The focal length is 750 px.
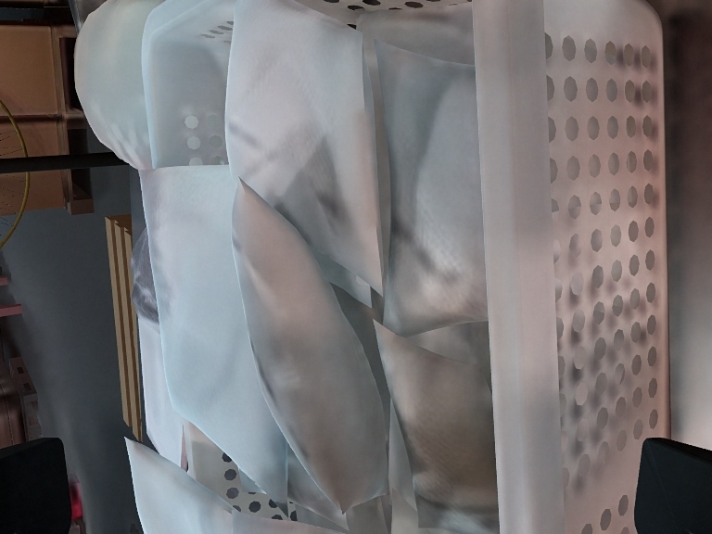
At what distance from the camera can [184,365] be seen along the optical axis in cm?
37.0

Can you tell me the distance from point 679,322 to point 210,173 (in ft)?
0.691

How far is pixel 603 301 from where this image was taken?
243mm

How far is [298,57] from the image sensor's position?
0.841 ft

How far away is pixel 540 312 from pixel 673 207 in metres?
0.115

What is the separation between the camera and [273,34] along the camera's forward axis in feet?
0.894

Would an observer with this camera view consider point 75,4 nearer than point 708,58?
No

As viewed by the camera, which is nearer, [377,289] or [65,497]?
[65,497]

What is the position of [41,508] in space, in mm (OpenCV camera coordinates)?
(-42, 32, 99)

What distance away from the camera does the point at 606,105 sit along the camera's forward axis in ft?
0.780

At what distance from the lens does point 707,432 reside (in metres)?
0.275

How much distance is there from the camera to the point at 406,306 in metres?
0.268

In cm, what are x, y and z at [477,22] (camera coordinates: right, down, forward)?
(3.1, -6.1, 18.7)

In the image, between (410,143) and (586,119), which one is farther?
(410,143)

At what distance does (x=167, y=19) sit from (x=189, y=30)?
12 millimetres

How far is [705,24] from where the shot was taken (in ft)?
0.831

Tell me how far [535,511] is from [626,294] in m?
0.091

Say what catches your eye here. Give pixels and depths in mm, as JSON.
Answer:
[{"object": "white pouch", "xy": [336, 445], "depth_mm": 262}, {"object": "white plastic basket", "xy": [512, 100], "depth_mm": 181}]
